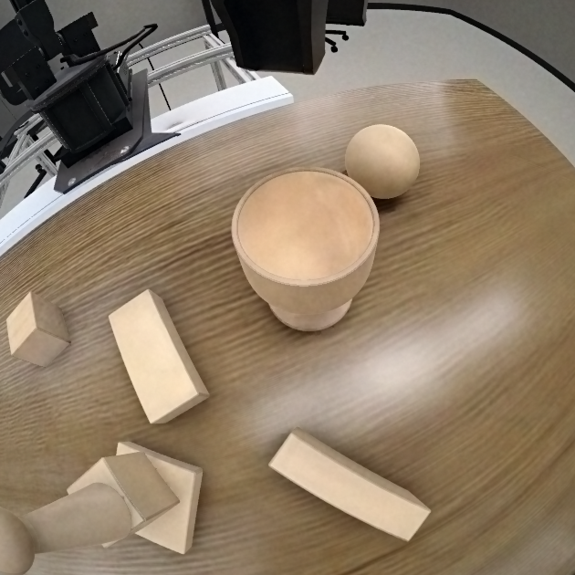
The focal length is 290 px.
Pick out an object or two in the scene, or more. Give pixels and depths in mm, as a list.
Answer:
- rectangular wooden block (297, 463): 84 mm
- wooden cube (47, 337): 123 mm
- wooden goblet (305, 269): 119 mm
- wooden ball (387, 176): 128 mm
- flat square wooden block (182, 523): 91 mm

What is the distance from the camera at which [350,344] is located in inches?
4.99

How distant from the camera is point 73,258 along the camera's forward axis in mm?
166

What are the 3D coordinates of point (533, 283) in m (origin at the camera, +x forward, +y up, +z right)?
(0.127, 0.003, 0.145)

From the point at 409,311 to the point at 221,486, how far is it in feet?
0.392

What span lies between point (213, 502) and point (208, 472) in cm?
1.5

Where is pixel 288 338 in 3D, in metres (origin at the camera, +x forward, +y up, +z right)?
(0.131, -0.023, 0.001)

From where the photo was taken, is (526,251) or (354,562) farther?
(526,251)

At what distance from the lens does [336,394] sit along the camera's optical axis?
119 mm

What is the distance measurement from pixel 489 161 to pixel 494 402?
6.74 inches

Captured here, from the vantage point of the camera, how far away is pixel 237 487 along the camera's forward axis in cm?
10.5

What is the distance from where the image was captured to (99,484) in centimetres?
7.2

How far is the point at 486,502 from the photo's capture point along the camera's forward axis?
0.087 meters

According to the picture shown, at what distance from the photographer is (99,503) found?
0.062 m

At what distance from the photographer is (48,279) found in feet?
0.532

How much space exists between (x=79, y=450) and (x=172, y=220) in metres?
0.150

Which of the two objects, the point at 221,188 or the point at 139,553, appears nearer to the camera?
the point at 139,553
